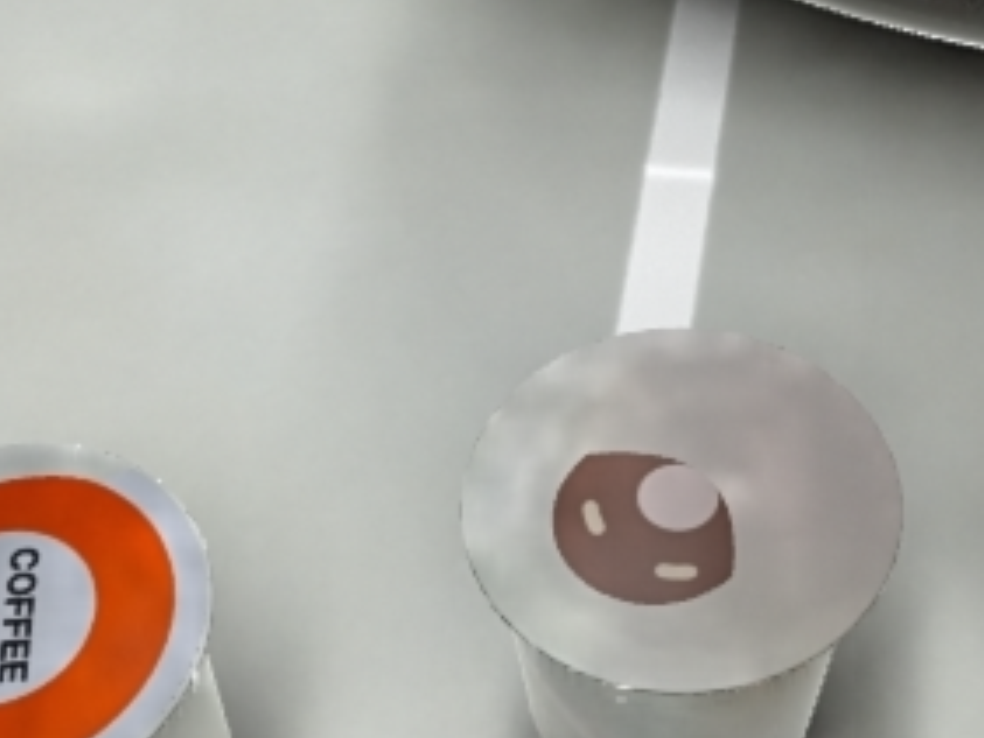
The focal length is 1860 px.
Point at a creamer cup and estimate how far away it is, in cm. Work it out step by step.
Pixel: (632, 470)
Edge pixels: (473, 454), (833, 646)
Size in the image = sqrt((833 - 473)**2 + (646 - 454)**2) = 408 px
True size ~ 4.7 cm
Depth = focal length * true size / size in the image = 1860 * 4.7 / 408 = 21.4 cm
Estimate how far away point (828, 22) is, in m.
0.32
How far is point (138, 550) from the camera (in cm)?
21.6
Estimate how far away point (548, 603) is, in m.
0.21
